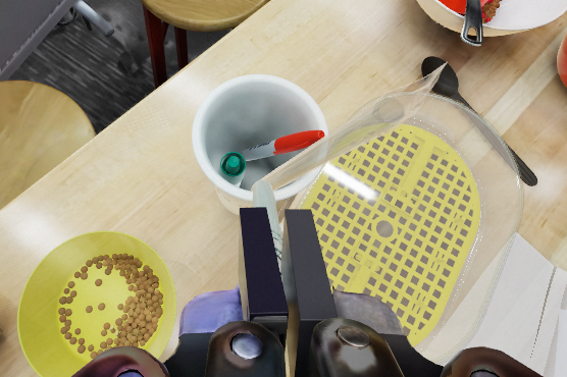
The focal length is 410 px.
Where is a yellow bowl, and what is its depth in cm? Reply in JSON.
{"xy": [32, 332], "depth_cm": 31.6}
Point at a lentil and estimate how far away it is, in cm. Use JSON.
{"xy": [140, 277], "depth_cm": 36.0}
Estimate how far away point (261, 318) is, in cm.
7.2
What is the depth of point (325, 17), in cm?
46.2
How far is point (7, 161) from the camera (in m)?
0.719
